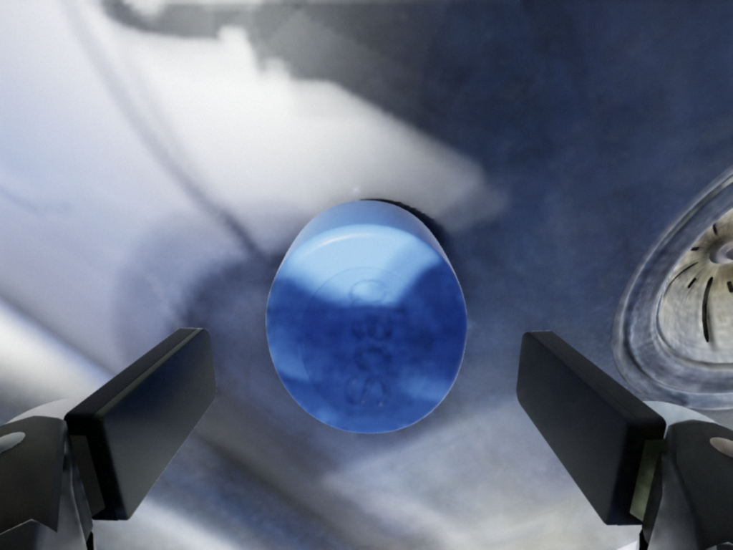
The point at (580, 339) sits 8.6 cm from the gripper's fingertips.
The fingertips would draw level with the point at (485, 399) after a forward move of 2.7 cm.
The point at (485, 399) is positioned to the gripper's right.
The axial distance from the jaws to the point at (193, 205) is 0.6 cm.
In the wrist camera image, pointing straight at the point at (193, 205) requires the gripper to move up.
The TCP, moving up or down in the tool frame to center on the point at (485, 399), needs to go 4.3 cm down.
